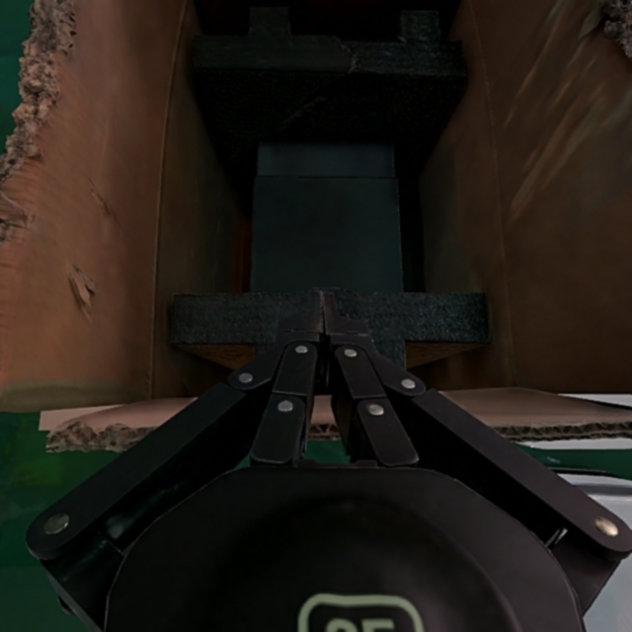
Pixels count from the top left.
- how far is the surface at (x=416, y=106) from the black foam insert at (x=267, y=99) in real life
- 160 mm
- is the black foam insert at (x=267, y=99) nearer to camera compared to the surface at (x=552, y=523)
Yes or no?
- No
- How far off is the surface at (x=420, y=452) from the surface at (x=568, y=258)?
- 192 mm
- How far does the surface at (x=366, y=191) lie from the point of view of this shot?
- 455 mm
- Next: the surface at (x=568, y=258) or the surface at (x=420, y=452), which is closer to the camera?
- The surface at (x=420, y=452)
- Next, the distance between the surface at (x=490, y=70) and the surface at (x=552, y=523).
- 384 mm
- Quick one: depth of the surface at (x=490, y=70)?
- 340 mm
